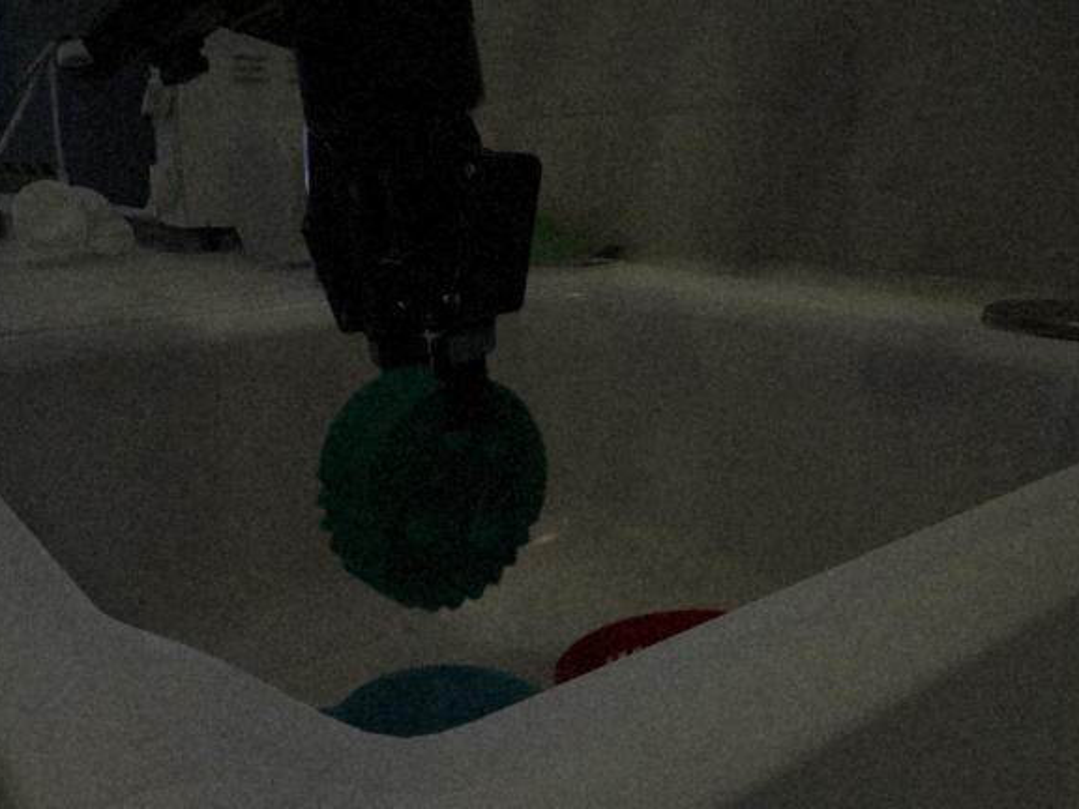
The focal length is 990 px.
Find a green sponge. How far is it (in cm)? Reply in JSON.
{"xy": [435, 536], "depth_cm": 39.8}
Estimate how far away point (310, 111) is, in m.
0.388
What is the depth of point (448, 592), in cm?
40.6
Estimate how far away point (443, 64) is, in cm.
37.2
